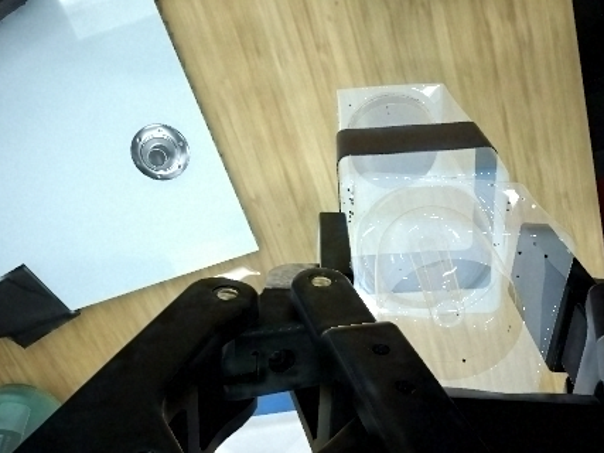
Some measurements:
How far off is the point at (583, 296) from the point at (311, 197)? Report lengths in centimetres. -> 23.2 cm.
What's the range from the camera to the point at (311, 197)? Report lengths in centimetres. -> 35.4 cm.
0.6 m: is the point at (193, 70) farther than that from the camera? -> Nope.
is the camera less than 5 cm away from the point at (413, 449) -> Nope.
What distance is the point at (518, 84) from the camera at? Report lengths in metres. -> 0.330 m.
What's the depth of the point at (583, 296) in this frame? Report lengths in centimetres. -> 13.0 cm.
